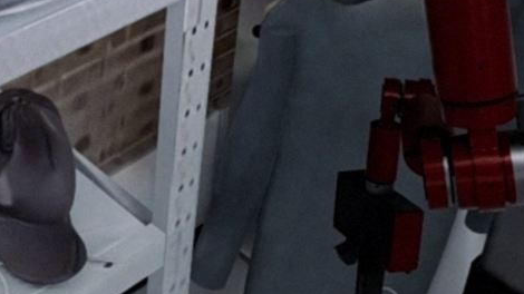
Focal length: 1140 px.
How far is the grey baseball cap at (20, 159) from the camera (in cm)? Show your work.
Actual size ≈ 25.6 cm
Endpoints: (11, 88), (37, 285)
Size in the image = √((37 - 11)² + (285 - 88)²) = 199 px
Depth = focal length × actual size / size in the image = 1140 × 25.6 / 199 = 146.7 cm
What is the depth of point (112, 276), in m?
1.409
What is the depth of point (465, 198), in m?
1.208
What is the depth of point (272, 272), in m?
1.858
